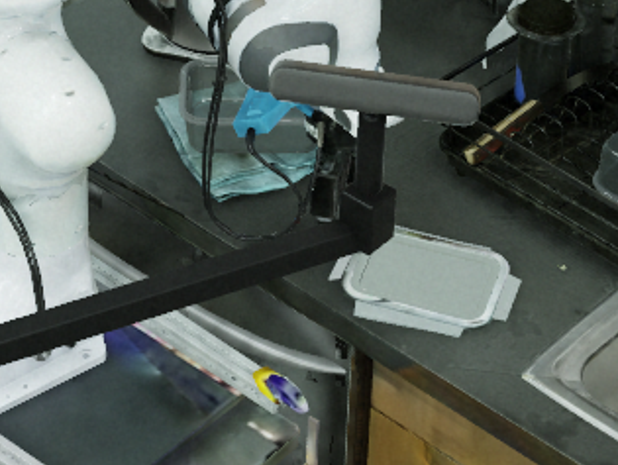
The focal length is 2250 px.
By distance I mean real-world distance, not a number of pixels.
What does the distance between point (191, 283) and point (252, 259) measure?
0.191ft

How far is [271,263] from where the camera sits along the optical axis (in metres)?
1.896

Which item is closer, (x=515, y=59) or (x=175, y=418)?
(x=175, y=418)

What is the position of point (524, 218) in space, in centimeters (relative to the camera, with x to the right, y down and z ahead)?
(26.0, -1.6, 270.4)

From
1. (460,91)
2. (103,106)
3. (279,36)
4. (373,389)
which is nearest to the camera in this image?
(460,91)

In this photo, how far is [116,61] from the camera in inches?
115.26

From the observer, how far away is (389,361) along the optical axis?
255.0 centimetres

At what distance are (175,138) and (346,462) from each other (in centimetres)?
45.3

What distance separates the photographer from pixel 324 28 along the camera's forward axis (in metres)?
2.347

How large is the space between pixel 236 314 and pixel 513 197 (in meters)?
0.363

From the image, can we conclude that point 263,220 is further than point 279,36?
Yes

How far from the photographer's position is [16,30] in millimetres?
2224

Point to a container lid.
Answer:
(440, 285)

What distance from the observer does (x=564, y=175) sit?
2.572 metres

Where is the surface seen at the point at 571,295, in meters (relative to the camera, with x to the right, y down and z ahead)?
(0.305, 0.073, 2.602)

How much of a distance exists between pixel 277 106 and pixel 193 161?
0.322 metres

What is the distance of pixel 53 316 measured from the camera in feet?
6.013

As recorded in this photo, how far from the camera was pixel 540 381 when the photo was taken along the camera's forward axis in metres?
2.487
